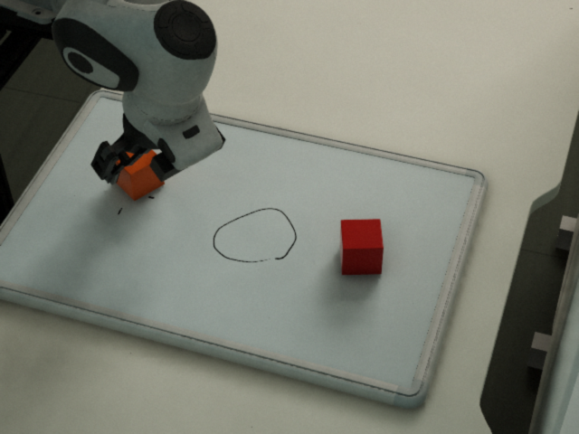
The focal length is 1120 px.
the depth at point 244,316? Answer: Approx. 1.36 meters
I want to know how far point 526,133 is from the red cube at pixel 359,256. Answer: Approx. 0.38 meters
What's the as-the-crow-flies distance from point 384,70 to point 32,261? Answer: Approx. 0.61 meters
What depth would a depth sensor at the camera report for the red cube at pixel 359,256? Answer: Approx. 1.38 meters
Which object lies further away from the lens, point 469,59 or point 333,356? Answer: Point 469,59
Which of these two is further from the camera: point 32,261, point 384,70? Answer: Point 384,70
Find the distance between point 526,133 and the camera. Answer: Approx. 1.60 meters
